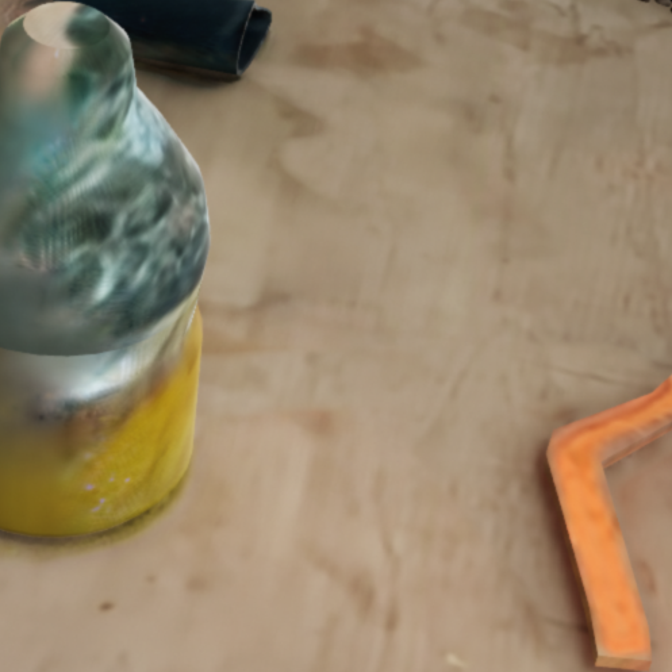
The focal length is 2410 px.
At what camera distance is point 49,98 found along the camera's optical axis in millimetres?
444

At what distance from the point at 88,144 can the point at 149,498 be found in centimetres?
8.5

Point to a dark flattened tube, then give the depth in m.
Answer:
(183,15), 0.628 m

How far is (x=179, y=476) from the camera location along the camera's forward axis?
506mm

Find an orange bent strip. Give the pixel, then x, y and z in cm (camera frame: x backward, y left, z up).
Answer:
(596,578), at (-49.6, -5.4, -5.0)

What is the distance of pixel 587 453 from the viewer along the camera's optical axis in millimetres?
526

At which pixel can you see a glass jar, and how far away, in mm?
(91,429), 475 mm

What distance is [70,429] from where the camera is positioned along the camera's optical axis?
473 millimetres

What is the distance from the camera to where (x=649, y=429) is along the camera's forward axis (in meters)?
0.536

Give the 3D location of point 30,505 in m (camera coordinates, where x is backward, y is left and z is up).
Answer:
(-0.486, 0.062, -0.034)

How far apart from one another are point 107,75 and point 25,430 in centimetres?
7.5

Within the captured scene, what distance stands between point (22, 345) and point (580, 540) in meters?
0.126

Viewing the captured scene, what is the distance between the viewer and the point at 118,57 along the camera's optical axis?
44.7cm

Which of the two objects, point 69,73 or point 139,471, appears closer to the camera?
point 69,73

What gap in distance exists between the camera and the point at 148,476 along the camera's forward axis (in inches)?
19.40

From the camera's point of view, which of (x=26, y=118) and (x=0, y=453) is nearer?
(x=26, y=118)

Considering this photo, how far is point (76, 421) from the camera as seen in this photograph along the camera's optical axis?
47.2 cm

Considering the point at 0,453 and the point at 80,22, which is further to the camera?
the point at 0,453

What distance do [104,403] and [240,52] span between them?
19.0 centimetres

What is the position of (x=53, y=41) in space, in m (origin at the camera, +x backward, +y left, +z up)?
(-0.444, 0.052, 0.054)
